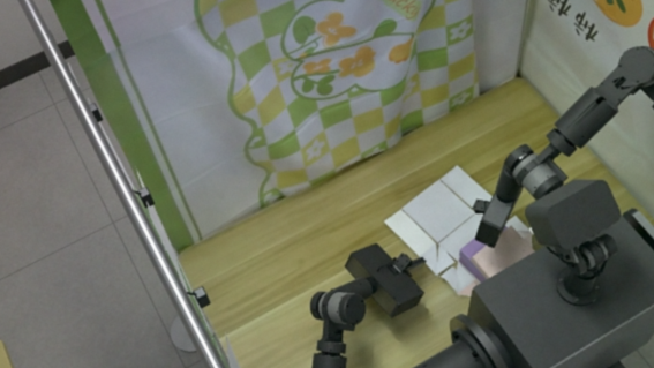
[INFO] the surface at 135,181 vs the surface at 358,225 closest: surface at 358,225
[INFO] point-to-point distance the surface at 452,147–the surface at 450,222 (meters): 0.2
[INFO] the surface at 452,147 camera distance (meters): 2.2
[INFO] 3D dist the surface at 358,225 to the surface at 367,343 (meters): 0.3
